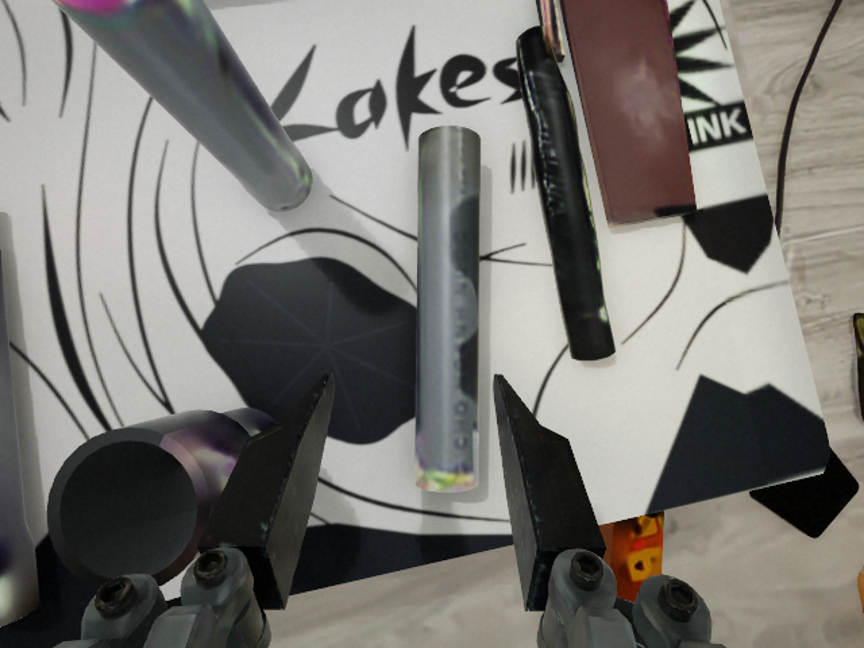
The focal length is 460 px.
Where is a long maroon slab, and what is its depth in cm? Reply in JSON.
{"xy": [639, 182], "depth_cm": 20.1}
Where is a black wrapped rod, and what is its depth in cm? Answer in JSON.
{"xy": [543, 124], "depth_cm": 20.1}
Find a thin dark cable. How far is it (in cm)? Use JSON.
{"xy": [810, 62], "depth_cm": 52.1}
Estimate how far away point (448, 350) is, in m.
0.18
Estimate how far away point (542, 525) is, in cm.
8.3
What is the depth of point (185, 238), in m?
0.20
